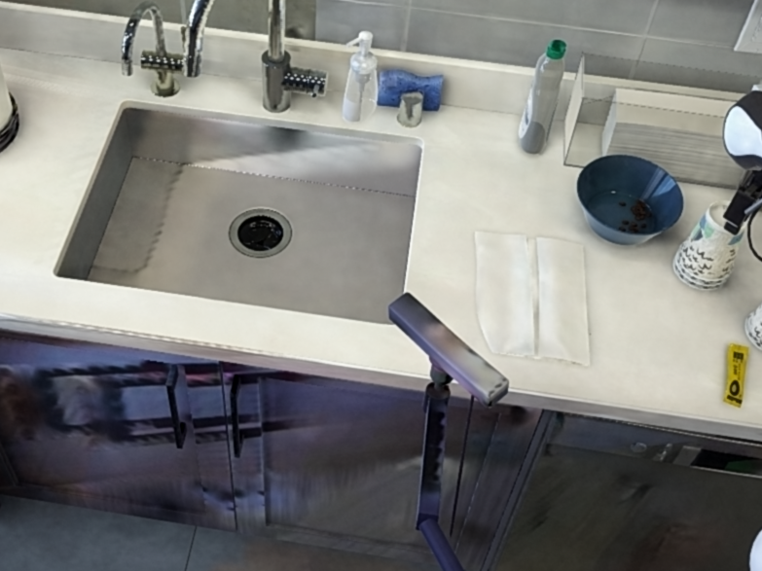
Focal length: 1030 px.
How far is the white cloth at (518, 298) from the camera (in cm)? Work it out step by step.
Real span ≈ 17.6 cm
Endpoints: (476, 300), (585, 297)
Span in the image = √((585 - 476)² + (300 - 297)²) = 109 px
Depth = focal length × real span / span in the image = 1030 × 17.6 / 109 = 166.3 cm
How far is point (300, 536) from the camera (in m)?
2.134
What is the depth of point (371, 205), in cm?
197.4
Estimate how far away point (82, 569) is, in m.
2.213
